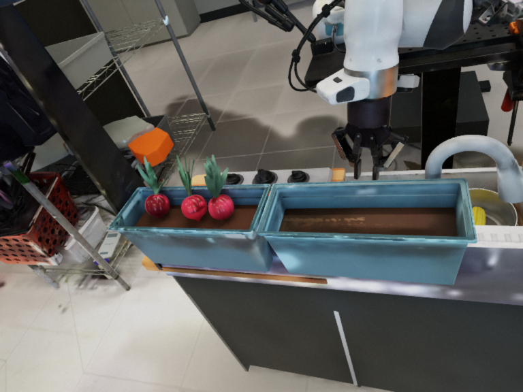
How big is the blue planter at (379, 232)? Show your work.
Real size ≈ 25.2 cm
Edge pixels: (264, 236), (475, 230)
Size in the image = sqrt((475 - 264)^2 + (236 - 230)^2) = 211 px
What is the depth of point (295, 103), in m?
2.250
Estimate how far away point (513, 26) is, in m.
0.689
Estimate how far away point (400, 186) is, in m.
0.480
